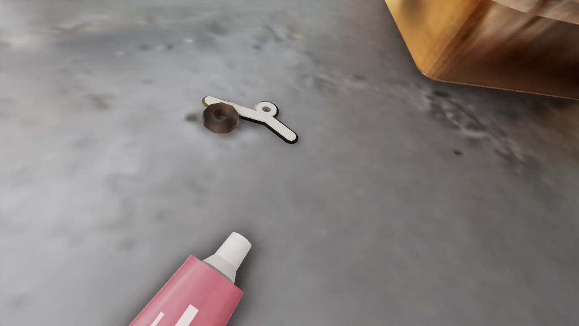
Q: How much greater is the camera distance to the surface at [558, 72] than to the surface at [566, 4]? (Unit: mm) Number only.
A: 65
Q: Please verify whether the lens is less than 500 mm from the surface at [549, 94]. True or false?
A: true
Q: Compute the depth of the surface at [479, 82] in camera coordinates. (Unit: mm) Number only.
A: 192
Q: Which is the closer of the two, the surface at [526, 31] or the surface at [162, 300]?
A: surface at [162, 300]
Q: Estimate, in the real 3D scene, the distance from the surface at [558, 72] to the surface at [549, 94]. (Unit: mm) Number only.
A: 36
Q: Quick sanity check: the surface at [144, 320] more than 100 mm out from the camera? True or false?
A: false
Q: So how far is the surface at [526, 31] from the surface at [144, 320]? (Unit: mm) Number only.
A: 233
